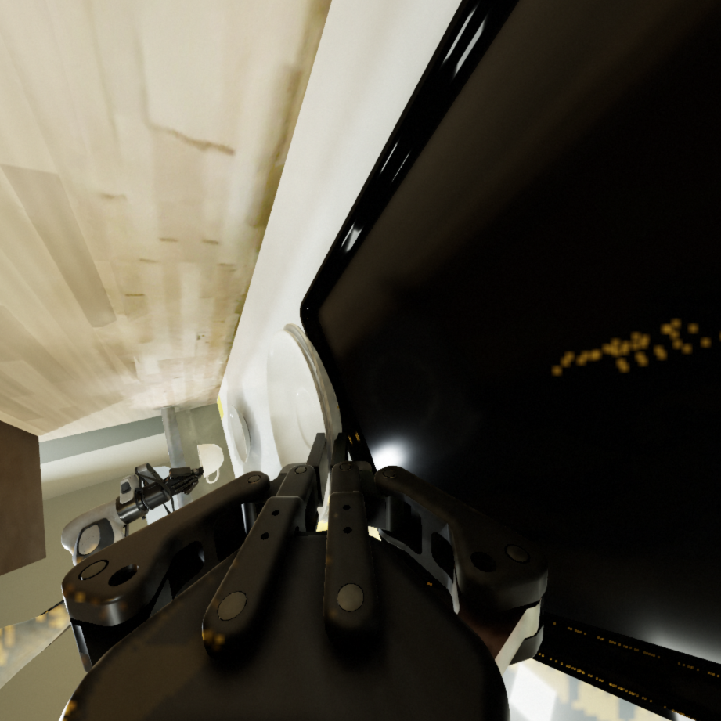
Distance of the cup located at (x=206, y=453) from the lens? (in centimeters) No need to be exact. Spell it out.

eighty-three centimetres

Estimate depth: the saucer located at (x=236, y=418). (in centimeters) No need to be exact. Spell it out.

seventy-two centimetres

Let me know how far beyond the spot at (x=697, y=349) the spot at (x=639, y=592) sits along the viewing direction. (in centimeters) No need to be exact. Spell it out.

two centimetres

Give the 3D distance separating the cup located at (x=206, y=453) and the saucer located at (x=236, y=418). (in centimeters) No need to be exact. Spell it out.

twenty-three centimetres

